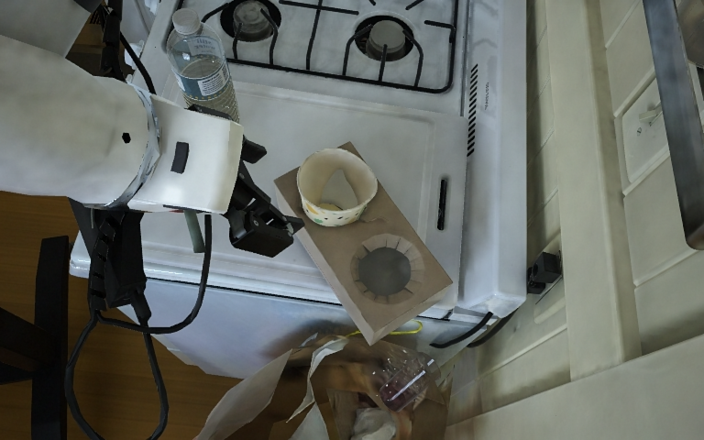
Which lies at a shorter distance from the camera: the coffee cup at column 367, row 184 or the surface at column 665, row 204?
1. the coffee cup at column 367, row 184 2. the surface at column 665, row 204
2
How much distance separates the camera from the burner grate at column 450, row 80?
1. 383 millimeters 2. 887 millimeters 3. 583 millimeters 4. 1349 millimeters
2
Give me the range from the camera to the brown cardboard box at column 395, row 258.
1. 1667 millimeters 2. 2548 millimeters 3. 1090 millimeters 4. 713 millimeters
4
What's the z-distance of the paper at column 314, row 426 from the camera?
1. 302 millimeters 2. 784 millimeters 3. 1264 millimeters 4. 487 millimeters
2
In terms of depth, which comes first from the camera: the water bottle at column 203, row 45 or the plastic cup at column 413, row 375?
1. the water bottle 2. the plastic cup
1
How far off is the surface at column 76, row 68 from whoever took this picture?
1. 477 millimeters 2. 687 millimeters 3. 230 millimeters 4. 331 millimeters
4
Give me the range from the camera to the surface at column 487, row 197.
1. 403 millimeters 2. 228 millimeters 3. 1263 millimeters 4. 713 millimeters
4
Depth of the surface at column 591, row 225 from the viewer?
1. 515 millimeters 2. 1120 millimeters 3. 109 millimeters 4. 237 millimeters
1
